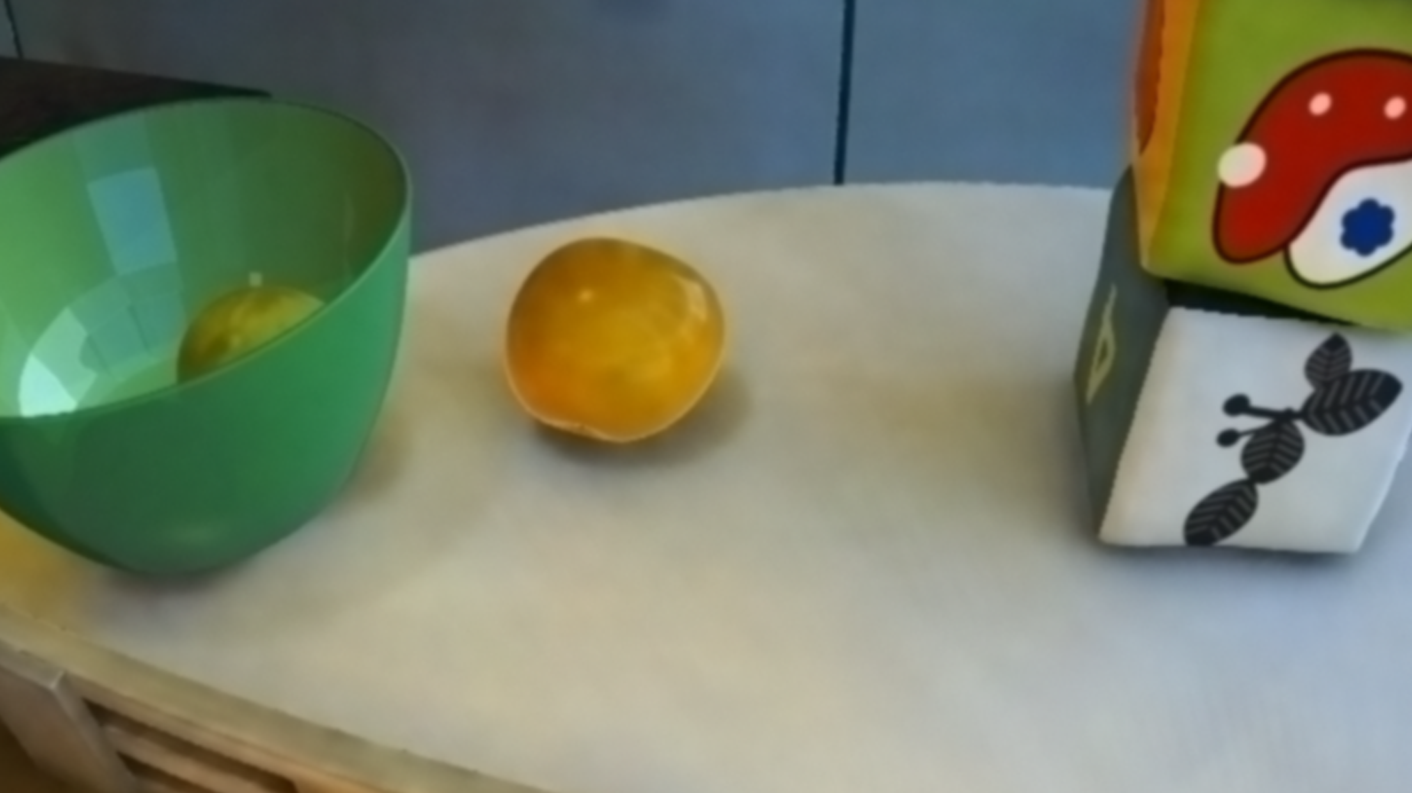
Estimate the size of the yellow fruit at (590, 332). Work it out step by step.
Physical size ≈ 5.8 cm
Opposite edges: (511, 306), (714, 374)
Apparent size = √((714 - 511)² + (374 - 306)²) = 214 px
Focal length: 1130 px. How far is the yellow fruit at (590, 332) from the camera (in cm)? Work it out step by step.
Depth = focal length × physical size / apparent size = 1130 × 5.8 / 214 = 30.6 cm
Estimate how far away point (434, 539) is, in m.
0.29
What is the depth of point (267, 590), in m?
0.28
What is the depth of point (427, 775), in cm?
17.5
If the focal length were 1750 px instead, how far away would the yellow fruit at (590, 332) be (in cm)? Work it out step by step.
Depth = focal length × physical size / apparent size = 1750 × 5.8 / 214 = 47.4 cm
